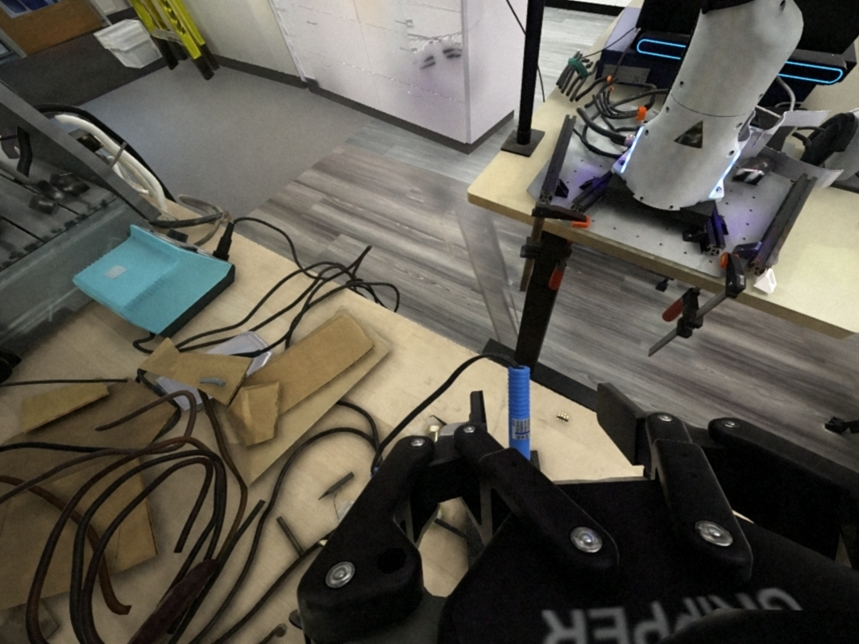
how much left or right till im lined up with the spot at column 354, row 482 16.5 cm to the left.
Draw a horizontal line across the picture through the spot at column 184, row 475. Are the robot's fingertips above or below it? Above.
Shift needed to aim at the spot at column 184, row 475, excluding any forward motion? 36.5 cm to the left, 17.2 cm down.
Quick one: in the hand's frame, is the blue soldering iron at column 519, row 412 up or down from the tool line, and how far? 3.9 cm down.
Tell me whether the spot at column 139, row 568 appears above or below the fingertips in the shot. Below.
